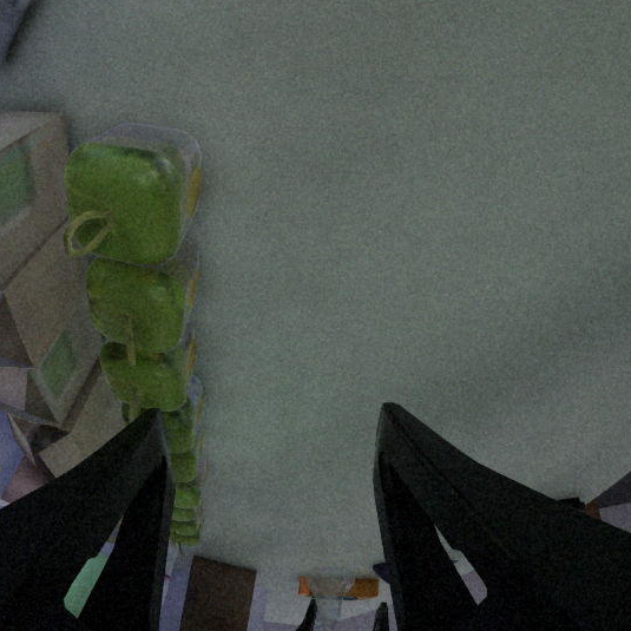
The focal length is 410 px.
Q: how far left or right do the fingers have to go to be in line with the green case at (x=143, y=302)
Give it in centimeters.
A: Left by 5.0 centimeters.
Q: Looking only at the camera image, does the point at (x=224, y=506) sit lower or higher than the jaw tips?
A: Lower.
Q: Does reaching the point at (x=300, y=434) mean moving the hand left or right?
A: Right.
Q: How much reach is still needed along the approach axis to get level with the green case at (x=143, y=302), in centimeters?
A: 7.1 centimeters.
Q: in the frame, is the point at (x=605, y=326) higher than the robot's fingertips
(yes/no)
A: Yes.
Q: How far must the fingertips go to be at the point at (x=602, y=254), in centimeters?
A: 18.7 centimeters.
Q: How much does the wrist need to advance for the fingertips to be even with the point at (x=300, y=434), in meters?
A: 0.139 meters.
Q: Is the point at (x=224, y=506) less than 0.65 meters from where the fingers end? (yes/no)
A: Yes.
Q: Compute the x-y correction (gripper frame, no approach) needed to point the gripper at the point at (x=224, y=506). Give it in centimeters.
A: Left by 5.1 centimeters, down by 32.5 centimeters.
